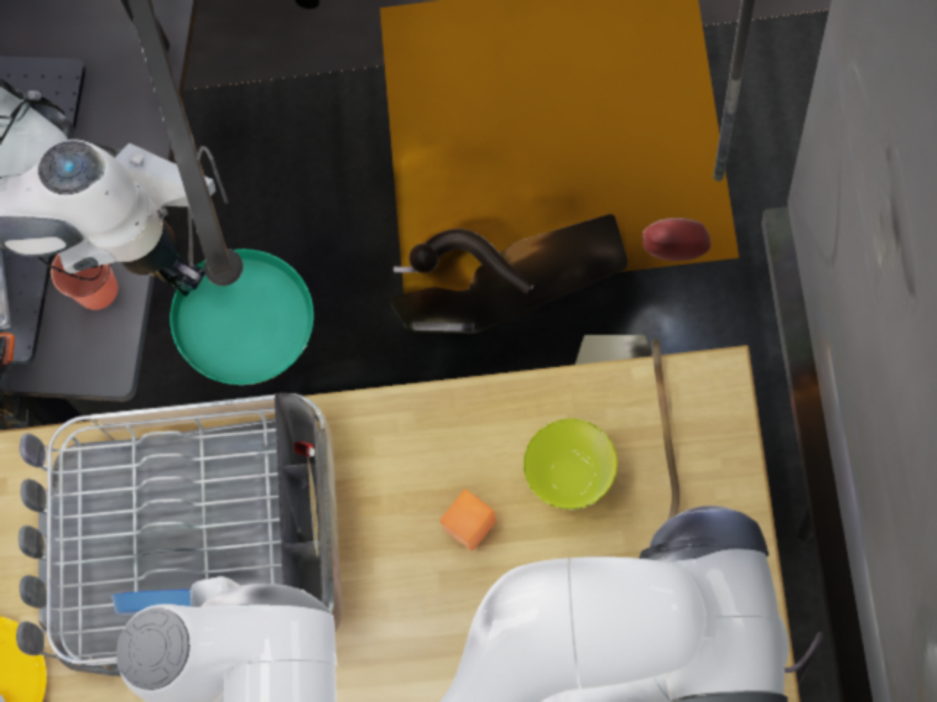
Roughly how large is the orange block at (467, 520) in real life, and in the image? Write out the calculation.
True size ≈ 6.1 cm
Edges: (454, 538), (482, 501)
Size in pixels = √((482 - 454)² + (538 - 501)²) = 46 px
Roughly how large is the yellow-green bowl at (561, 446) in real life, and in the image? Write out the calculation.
True size ≈ 12.0 cm
Edges: (523, 463), (617, 463)
Size in pixels = 617 - 523 = 94 px
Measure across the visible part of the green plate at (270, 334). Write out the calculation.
True size ≈ 18.3 cm
Edges: (186, 361), (302, 280)
Size in pixels = √((302 - 186)² + (361 - 280)²) = 141 px
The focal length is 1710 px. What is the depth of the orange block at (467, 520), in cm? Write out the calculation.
Depth = focal length · true size / size in pixels = 1710 · 6.1 / 46 = 226.8 cm
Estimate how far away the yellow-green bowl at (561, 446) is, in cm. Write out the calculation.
Depth = focal length · true size / size in pixels = 1710 · 12.0 / 94 = 218.3 cm
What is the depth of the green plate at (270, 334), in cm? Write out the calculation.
Depth = focal length · true size / size in pixels = 1710 · 18.3 / 141 = 221.9 cm
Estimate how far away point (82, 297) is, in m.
2.250
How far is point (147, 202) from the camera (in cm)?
201.5
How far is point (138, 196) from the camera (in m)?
1.998
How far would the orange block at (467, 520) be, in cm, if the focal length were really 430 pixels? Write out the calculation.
Depth = focal length · true size / size in pixels = 430 · 6.1 / 46 = 57.0 cm
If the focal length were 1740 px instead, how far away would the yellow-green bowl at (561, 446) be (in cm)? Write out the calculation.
Depth = focal length · true size / size in pixels = 1740 · 12.0 / 94 = 222.1 cm
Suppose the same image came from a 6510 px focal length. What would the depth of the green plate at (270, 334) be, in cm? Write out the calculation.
Depth = focal length · true size / size in pixels = 6510 · 18.3 / 141 = 844.9 cm
